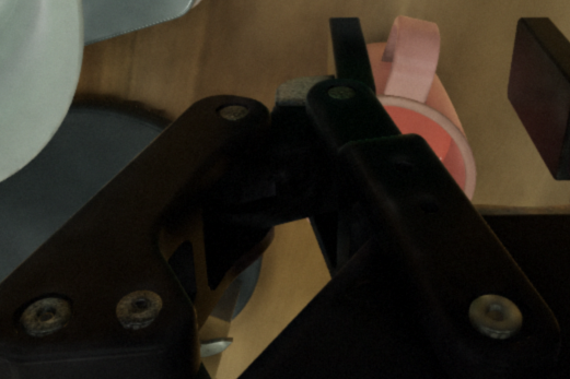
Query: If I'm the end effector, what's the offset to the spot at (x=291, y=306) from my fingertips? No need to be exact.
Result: Along the gripper's own axes, the spot at (x=291, y=306) is offset from the fingertips by 0.04 m to the left, 0.19 m down and 0.11 m forward.
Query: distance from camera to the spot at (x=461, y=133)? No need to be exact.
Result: The camera sees the spot at (x=461, y=133) at a depth of 0.22 m.
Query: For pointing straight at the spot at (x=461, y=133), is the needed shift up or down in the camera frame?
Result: In image space, the end effector points at the spot at (x=461, y=133) after moving down.
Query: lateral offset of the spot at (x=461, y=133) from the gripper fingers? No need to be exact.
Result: Compared with the fingertips, the spot at (x=461, y=133) sits off to the side by 0.02 m to the right.
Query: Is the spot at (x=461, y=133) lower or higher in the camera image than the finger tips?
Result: In the camera image, the spot at (x=461, y=133) appears lower than the finger tips.
